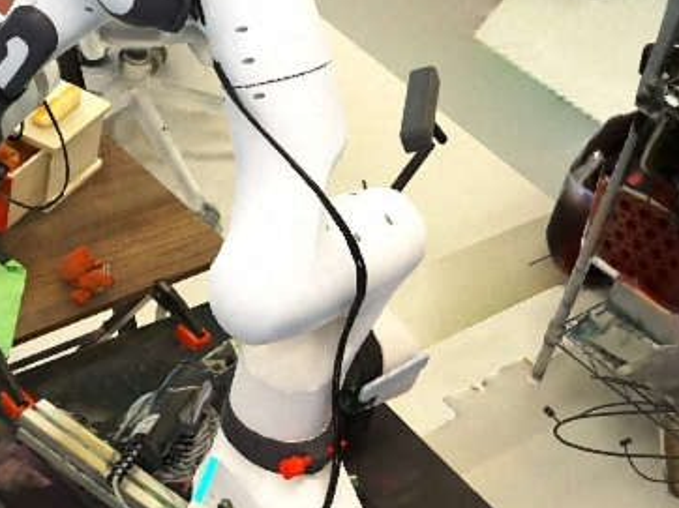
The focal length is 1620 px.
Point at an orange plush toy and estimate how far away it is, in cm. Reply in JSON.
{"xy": [79, 272], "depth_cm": 210.3}
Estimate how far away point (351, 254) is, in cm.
147.8
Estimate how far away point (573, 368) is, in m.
3.26
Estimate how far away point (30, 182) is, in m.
2.18
